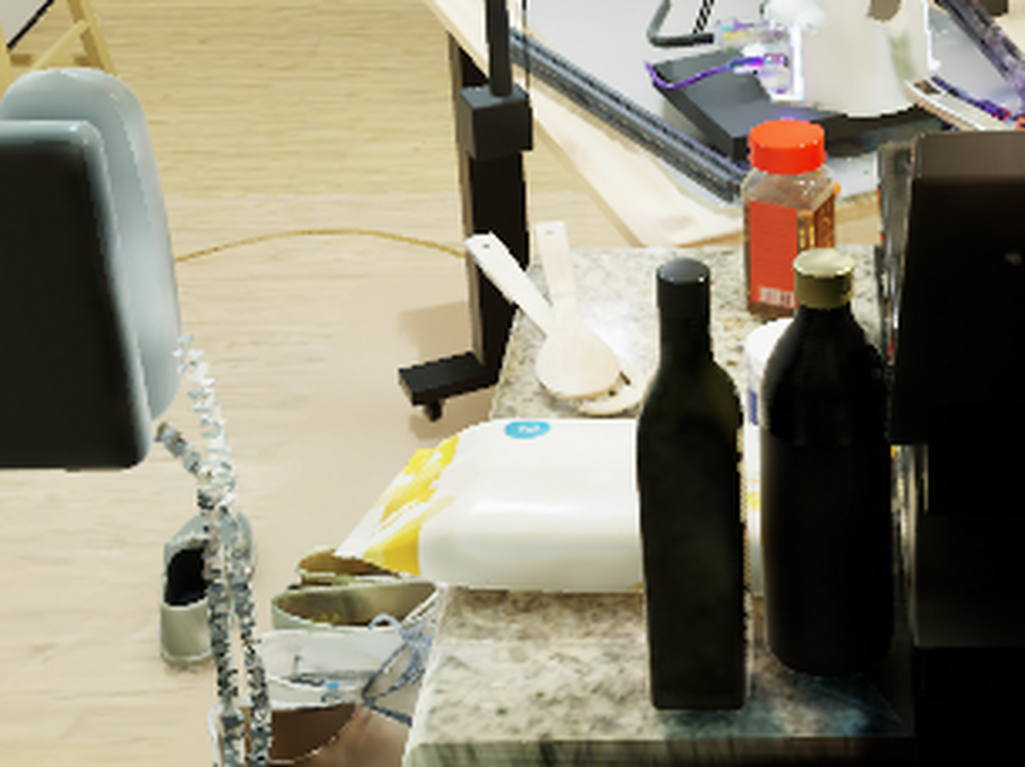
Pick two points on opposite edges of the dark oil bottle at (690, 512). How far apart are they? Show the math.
Actual size ≈ 5.8 cm
Endpoints: (640, 515), (746, 510)
Apparent size = √((746 − 640)² + (515 − 510)²) = 106 px
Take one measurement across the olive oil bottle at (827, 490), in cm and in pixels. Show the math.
Actual size ≈ 7.5 cm
Endpoints: (761, 490), (894, 490)
Apparent size = 894 − 761 = 133 px
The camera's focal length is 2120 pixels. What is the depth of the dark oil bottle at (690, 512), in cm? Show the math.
Depth = focal length × actual size ÷ apparent size = 2120 × 5.8 ÷ 106 = 116.0 cm
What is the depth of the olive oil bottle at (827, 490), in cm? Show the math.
Depth = focal length × actual size ÷ apparent size = 2120 × 7.5 ÷ 133 = 119.5 cm
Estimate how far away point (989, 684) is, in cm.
122.3
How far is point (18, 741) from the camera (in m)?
2.46
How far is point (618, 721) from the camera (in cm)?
120.3
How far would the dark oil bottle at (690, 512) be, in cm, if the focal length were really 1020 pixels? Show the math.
Depth = focal length × actual size ÷ apparent size = 1020 × 5.8 ÷ 106 = 55.8 cm
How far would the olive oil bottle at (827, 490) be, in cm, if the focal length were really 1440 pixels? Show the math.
Depth = focal length × actual size ÷ apparent size = 1440 × 7.5 ÷ 133 = 81.2 cm
